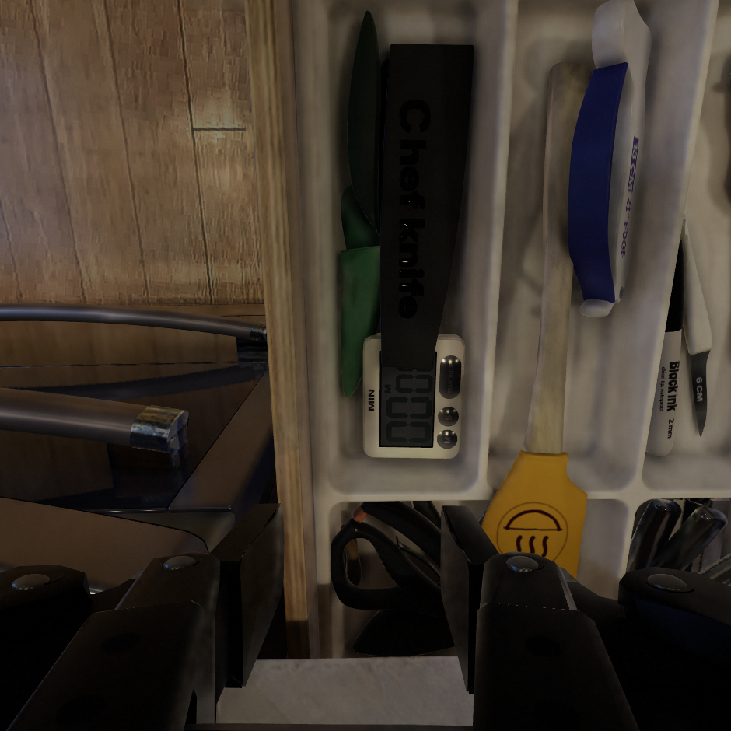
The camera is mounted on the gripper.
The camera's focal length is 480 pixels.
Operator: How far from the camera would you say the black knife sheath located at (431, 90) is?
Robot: 25 cm
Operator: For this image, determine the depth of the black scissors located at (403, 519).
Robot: 29 cm
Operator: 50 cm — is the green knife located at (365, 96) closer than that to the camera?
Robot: yes
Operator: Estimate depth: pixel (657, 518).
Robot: 31 cm
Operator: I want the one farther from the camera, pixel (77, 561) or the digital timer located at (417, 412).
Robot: the digital timer located at (417, 412)
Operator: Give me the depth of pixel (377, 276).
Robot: 27 cm
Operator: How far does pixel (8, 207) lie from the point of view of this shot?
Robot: 99 cm
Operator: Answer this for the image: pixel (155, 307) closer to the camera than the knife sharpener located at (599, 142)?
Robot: no
